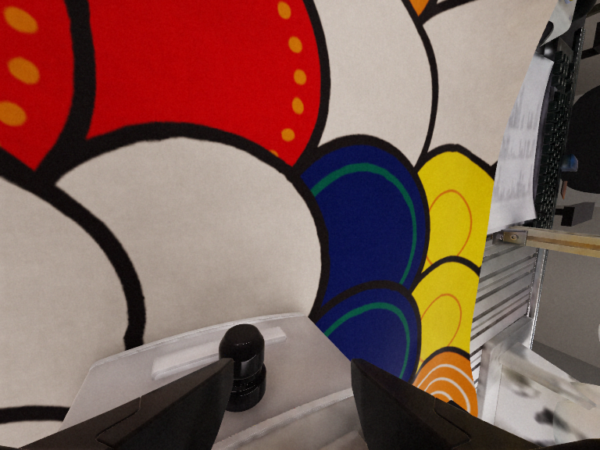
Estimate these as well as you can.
3D dist point [530, 236] to the black keyboard at pixel [551, 158]:
174 millimetres.
measured depth of point [42, 80]:
121 millimetres.
the black keyboard at pixel [551, 158] distance to camera:
430 millimetres.
est. distance point [42, 80] to point [258, 289]:
192 millimetres.
camera range to point [343, 448]:
95 millimetres.
